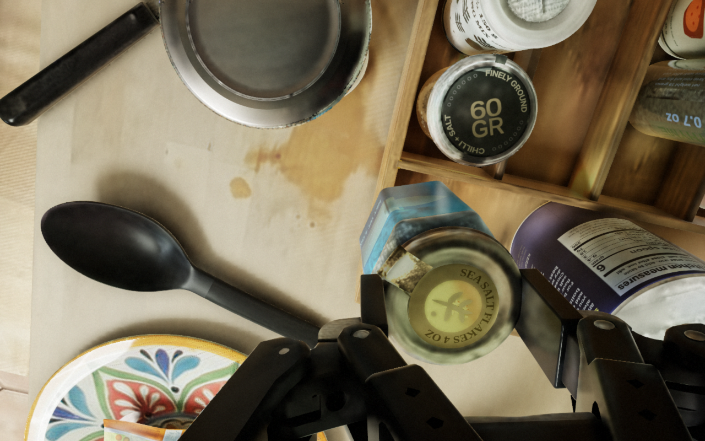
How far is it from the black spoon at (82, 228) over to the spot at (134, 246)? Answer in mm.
38
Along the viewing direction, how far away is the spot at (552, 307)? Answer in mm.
134
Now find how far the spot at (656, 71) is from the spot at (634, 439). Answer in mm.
288
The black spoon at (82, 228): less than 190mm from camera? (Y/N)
N
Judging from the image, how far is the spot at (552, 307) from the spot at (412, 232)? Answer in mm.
52
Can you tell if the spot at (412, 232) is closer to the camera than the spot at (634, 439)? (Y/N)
N
